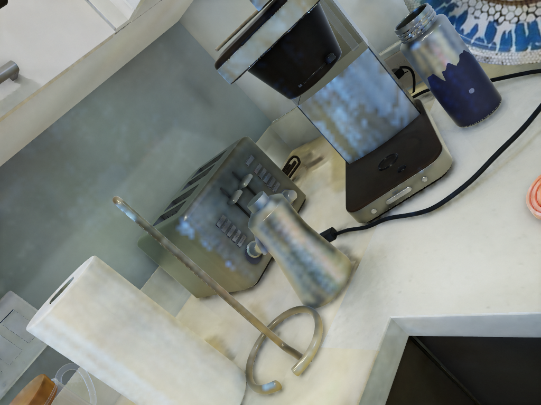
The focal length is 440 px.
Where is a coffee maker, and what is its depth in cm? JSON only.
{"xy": [402, 164], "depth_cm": 67.3}
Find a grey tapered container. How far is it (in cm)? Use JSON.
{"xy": [272, 233], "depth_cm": 60.2}
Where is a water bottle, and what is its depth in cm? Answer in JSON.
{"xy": [453, 57], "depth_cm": 63.2}
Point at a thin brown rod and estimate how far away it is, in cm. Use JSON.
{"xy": [256, 12], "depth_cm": 62.2}
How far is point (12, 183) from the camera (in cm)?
89.8
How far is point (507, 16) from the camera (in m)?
0.68
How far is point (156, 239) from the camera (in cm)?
53.3
